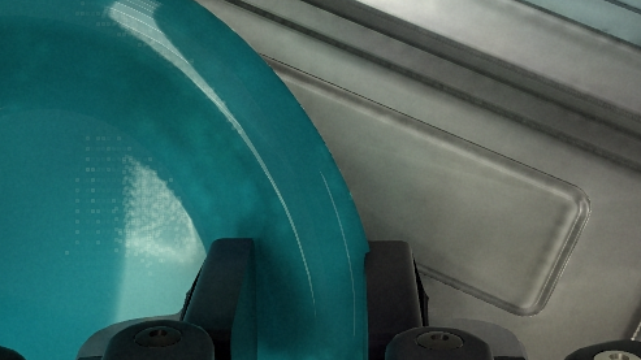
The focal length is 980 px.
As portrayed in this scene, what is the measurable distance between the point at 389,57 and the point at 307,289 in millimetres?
48

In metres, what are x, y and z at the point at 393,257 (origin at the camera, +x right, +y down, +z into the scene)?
(0.010, 0.011, 0.140)

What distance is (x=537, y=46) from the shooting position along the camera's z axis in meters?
0.153

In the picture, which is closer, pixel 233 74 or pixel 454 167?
pixel 233 74

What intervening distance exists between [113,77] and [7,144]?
0.026m

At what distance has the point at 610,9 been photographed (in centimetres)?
15.2

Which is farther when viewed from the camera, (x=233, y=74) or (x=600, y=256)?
(x=600, y=256)

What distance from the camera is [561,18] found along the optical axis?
0.151m

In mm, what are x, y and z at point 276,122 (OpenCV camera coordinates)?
(-6, -8, 137)

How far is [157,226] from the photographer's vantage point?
0.517ft

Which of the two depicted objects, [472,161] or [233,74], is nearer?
[233,74]

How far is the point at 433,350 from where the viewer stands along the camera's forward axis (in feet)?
0.342

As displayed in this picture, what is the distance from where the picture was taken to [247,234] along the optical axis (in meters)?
0.151

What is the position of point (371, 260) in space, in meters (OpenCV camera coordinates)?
(0.007, 0.011, 0.139)

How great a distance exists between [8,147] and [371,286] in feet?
0.222

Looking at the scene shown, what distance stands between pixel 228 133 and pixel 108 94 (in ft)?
0.079

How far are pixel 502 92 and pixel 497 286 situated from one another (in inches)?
1.38

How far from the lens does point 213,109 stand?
0.138 metres

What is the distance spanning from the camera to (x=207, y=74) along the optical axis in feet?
0.448

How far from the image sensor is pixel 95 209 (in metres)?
0.160

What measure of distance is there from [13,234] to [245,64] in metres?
0.056
